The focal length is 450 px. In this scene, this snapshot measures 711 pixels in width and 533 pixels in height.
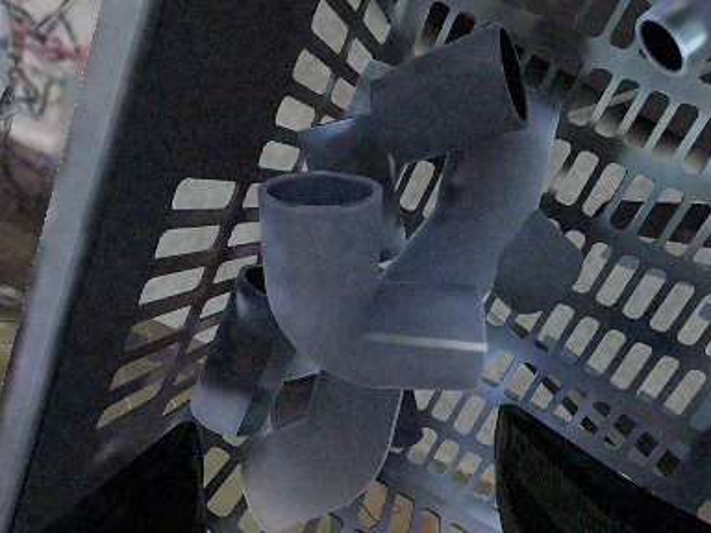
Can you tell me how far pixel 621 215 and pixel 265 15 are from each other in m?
0.779

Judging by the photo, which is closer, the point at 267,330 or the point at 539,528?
the point at 539,528

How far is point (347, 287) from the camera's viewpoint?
166mm

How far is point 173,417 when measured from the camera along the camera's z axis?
23.2 cm

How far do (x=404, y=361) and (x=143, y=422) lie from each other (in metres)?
0.124

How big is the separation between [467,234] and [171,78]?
134 millimetres

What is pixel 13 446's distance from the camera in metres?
0.143

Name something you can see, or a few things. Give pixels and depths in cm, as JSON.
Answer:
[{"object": "pipe fitting", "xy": [254, 376], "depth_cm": 21.5}, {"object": "grey plastic elbow", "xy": [311, 276], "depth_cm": 16.1}, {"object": "grey plastic basket", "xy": [110, 204], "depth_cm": 12.6}]

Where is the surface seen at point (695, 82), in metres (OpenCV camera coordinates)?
(0.169, -0.092, 0.224)

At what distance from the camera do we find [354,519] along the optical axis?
0.253 meters

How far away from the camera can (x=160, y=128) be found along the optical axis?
0.422 ft

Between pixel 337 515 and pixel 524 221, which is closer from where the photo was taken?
pixel 524 221

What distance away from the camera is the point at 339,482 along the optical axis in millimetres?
207

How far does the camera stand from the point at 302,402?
0.864 ft

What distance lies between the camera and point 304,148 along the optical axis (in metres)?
0.198

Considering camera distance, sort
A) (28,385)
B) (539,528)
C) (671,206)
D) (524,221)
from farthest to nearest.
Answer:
1. (671,206)
2. (524,221)
3. (28,385)
4. (539,528)

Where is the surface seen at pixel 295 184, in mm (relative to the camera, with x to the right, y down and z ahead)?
(-25, -34, 187)

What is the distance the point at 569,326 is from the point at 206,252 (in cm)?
20.2
